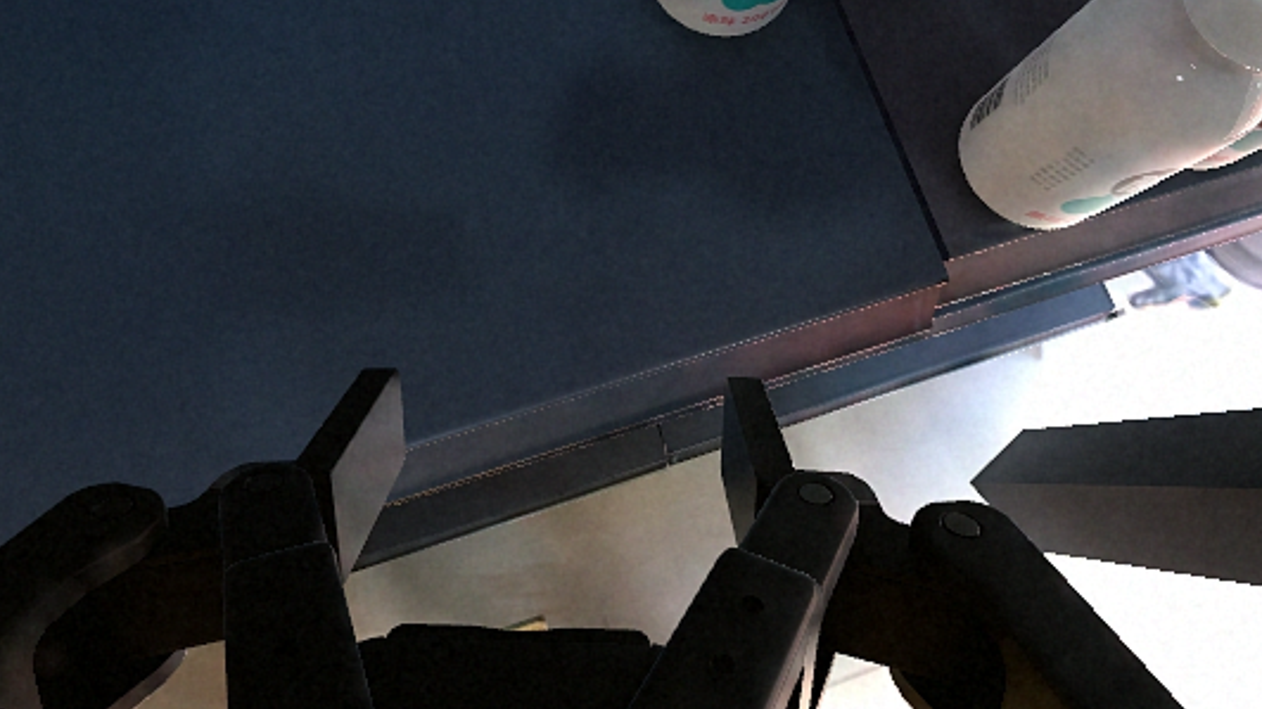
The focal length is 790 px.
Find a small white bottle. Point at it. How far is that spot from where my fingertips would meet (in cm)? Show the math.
Where the fingertips would meet: pixel (564, 403), depth ≈ 16.5 cm
Small white bottle: pixel (1113, 136), depth ≈ 23.3 cm
Forward = object depth − fingertip depth = 23.3 − 16.5 = 6.8 cm
Right of the fingertips ≈ 15.7 cm
Down from the fingertips ≈ -6.5 cm
Straight-line distance = √(forward² + right² + down²) = √(6.8² + 15.7² + (-6.5)²) = 18.3 cm
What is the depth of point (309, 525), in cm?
10.2
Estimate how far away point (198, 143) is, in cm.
28.7
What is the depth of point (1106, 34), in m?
0.23
